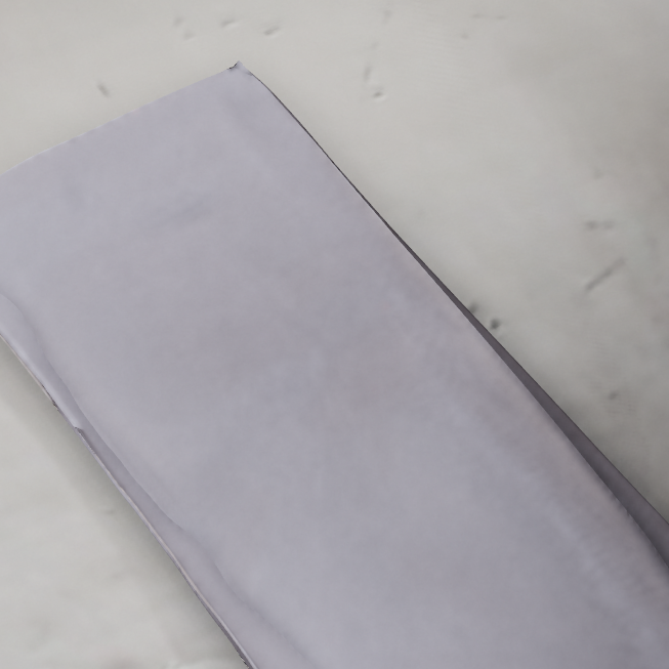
Q1. What is the distance between the camera and the grey pouch at <265, 328>?
[a] 15.1 cm
[b] 30.2 cm
A1. [b] 30.2 cm

Q2. Of the spot at pixel <391, 11> and the spot at pixel <37, 614>, which has the smaller depth?
[a] the spot at pixel <391, 11>
[b] the spot at pixel <37, 614>
A2. [b] the spot at pixel <37, 614>

Q3. Along the viewing direction, how far away is the spot at pixel <516, 585>?
[a] 41.2 cm
[b] 26.5 cm
[c] 63.9 cm
[d] 99.2 cm
A3. [b] 26.5 cm

Q4. Need depth of the spot at pixel <518, 268> from the camera.
[a] 33.3 cm
[b] 15.9 cm
[c] 7.6 cm
A4. [a] 33.3 cm

Q5. need distance the spot at pixel <270, 357> to the grey pouch at <265, 328>
A5. 0.8 cm.

Q6. What's the distance to the spot at pixel <338, 3> from the camera position?
[a] 76.5 cm
[b] 39.5 cm
A6. [b] 39.5 cm

Q7. the depth at the spot at pixel <270, 357>?
[a] 52.4 cm
[b] 163.9 cm
[c] 29.6 cm
[d] 92.6 cm
A7. [c] 29.6 cm

Q8. How far back from the lens is the spot at pixel <595, 132>?
[a] 16.9 cm
[b] 36.0 cm
[c] 76.9 cm
A8. [b] 36.0 cm

